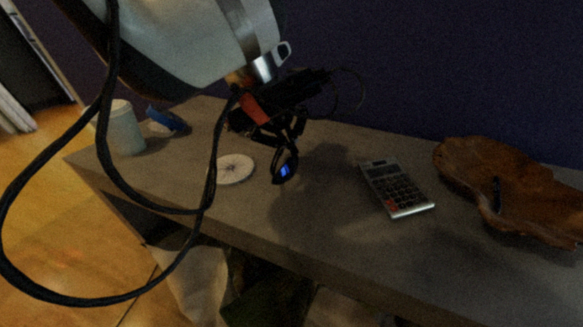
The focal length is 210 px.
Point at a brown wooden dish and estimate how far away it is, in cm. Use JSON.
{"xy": [525, 179], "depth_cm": 44.5}
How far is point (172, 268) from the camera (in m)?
0.192
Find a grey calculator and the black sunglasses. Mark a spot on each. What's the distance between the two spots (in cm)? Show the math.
Grey calculator: pixel (383, 183), depth ≈ 43.8 cm
Black sunglasses: pixel (286, 171), depth ≈ 42.1 cm
Offset across the image ≈ 20.2 cm
Depth offset = 43.8 - 42.1 = 1.7 cm
Total distance = sqrt(offset across the image^2 + depth offset^2) = sqrt(20.2^2 + 1.7^2) = 20.3 cm
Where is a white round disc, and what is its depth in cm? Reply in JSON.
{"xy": [232, 171], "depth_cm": 47.3}
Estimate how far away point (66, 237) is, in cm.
114.6
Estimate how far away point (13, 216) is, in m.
1.241
